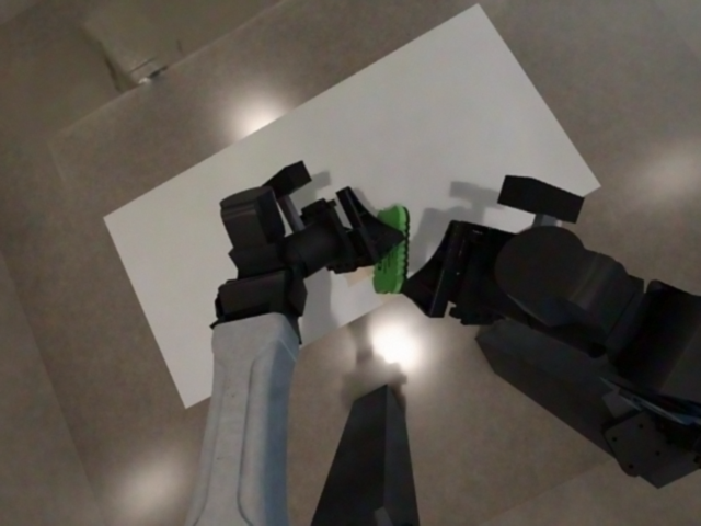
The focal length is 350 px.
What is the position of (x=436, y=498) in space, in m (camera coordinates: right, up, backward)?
(0.304, -0.829, -1.245)

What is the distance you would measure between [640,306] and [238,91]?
1601mm

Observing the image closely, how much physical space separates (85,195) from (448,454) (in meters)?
1.794

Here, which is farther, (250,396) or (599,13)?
(599,13)

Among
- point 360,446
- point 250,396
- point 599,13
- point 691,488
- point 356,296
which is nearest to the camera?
point 250,396

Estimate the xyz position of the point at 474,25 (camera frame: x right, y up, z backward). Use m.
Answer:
(0.223, 0.425, -0.631)

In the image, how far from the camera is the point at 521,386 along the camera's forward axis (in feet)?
3.156

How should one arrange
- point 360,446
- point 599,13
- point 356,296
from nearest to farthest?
point 356,296
point 360,446
point 599,13

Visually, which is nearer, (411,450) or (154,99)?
(411,450)

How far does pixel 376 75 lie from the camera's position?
2.108ft

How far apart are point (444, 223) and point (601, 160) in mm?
1079

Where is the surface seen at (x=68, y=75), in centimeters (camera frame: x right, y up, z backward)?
(-126.9, 84.5, -158.7)

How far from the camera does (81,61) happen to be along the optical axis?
1586 millimetres

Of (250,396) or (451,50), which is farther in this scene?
(451,50)

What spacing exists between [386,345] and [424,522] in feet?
2.038

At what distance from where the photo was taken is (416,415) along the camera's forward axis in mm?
1279

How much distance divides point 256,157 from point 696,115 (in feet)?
5.224

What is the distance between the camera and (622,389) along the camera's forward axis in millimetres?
235

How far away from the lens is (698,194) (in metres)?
1.250

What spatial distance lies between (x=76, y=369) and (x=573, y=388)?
1.735 meters

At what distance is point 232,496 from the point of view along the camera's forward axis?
0.211 meters

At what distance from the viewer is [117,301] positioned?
4.761 ft

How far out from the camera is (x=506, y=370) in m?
1.048
